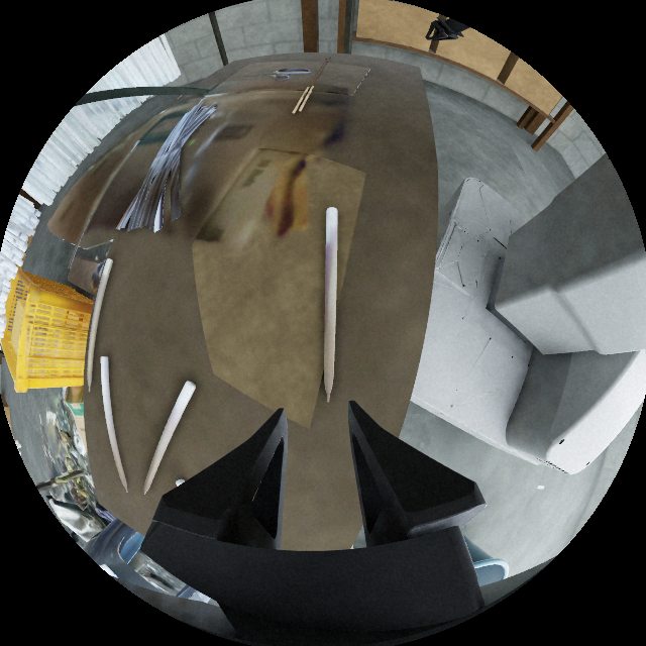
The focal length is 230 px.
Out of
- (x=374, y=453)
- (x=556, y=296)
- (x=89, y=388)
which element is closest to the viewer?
(x=374, y=453)

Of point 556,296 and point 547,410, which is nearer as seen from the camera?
point 556,296

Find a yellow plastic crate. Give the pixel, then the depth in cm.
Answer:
[69, 299], 38.2 cm

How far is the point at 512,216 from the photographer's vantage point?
1.145ft

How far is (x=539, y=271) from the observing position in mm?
185

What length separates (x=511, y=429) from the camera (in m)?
0.266

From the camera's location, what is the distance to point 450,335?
0.307 meters

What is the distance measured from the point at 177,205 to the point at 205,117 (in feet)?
0.829

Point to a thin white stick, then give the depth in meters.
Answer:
[329,340], 0.202 meters

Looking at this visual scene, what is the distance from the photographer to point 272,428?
8.2 centimetres

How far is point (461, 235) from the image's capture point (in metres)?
0.338

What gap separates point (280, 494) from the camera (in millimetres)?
77

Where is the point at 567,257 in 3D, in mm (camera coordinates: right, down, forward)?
(265, -71, 136)

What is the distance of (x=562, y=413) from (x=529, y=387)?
0.321 ft

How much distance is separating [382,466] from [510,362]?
40.1 centimetres

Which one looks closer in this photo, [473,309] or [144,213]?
[144,213]

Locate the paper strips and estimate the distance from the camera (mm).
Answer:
(141, 201), 240 mm

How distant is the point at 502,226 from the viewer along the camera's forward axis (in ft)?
1.125

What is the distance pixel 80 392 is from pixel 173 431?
2.655ft

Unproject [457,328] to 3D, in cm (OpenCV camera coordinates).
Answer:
(20.8, 0.9, 30.9)
